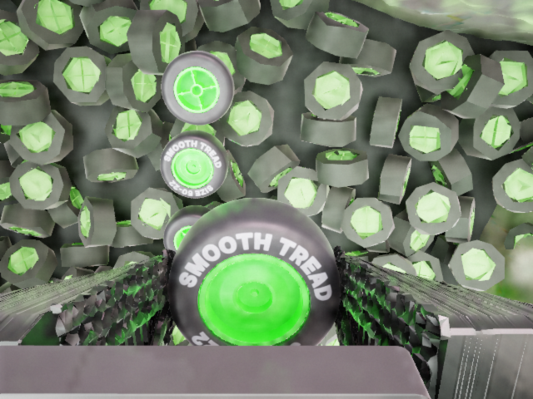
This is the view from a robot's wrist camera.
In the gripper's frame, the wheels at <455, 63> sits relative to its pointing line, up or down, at 51 millimetres up.
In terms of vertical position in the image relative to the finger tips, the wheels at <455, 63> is further up.
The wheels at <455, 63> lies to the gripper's right.
